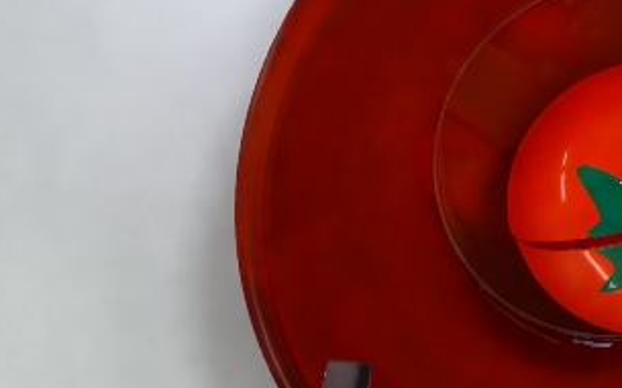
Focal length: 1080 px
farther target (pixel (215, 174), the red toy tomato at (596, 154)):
pixel (215, 174)
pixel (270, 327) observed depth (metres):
0.216
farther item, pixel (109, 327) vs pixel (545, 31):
pixel (109, 327)
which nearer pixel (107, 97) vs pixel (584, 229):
pixel (584, 229)
